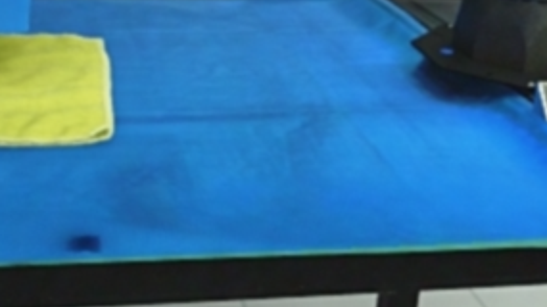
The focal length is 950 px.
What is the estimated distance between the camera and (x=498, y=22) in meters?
0.951

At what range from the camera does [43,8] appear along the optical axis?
1.187m

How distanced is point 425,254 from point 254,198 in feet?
0.433

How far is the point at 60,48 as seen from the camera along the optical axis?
0.989m

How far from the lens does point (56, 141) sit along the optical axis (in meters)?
0.779

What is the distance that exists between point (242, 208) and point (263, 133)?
0.153 m

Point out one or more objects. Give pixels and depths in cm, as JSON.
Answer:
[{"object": "yellow towel", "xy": [31, 96], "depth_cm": 85.0}]

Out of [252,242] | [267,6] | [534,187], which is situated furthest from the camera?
[267,6]

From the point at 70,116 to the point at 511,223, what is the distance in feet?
1.224

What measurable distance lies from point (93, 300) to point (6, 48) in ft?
1.237

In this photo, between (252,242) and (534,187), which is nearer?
(252,242)

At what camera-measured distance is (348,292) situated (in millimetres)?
774

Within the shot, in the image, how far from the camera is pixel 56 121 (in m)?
0.804

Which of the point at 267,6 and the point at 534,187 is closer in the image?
the point at 534,187

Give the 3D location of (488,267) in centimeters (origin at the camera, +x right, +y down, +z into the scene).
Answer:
(15.1, 8.0, 69.2)

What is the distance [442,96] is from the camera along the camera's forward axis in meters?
0.969

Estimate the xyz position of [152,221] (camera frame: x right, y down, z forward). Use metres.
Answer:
(-0.086, 0.048, 0.671)

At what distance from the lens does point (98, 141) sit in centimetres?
79.5
